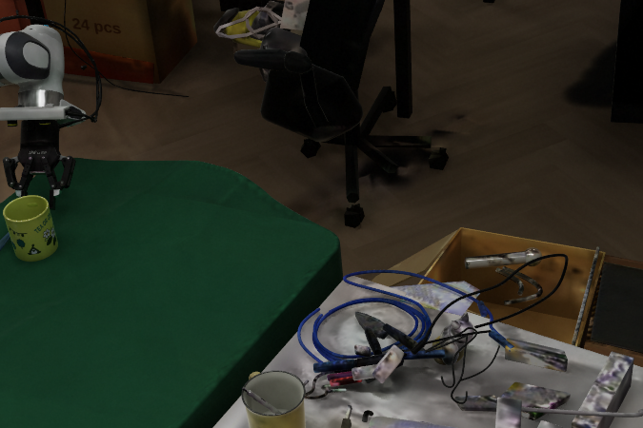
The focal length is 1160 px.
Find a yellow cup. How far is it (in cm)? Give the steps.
Position in the image: (29, 232)
Edges: (22, 196), (41, 259)
Span in the image = sqrt((41 - 22)^2 + (259 - 196)^2) = 66 px
Actual span ≈ 12.5 cm
Distance = focal length * actual span / span in the image = 1160 * 12.5 / 66 = 219.7 cm
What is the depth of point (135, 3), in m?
4.024
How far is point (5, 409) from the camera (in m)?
1.874
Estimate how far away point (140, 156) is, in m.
3.829
